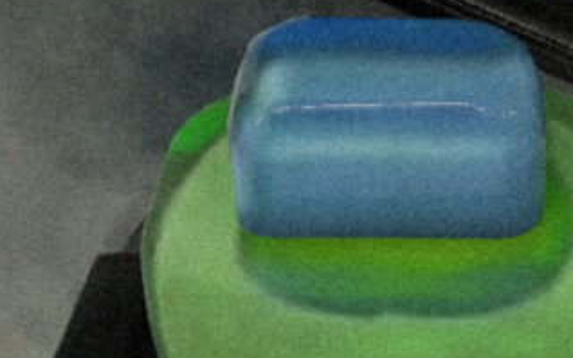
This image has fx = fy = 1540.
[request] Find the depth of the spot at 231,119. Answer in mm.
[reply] 102
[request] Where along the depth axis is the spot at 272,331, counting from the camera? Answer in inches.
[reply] 4.1
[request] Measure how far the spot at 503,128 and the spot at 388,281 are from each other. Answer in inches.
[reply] 0.5
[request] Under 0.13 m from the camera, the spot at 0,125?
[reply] No
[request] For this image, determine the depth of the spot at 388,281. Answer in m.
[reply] 0.101
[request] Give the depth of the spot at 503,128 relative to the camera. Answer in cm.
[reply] 9.8
